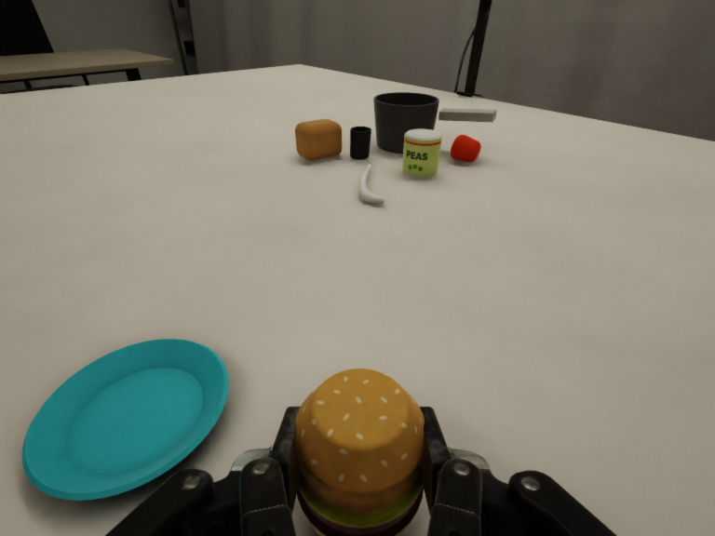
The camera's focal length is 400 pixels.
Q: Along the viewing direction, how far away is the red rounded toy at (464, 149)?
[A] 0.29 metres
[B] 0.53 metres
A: B
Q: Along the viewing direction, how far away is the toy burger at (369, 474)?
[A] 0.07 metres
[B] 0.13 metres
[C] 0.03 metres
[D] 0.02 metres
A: B
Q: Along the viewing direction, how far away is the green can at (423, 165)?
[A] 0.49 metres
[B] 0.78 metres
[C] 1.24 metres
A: A
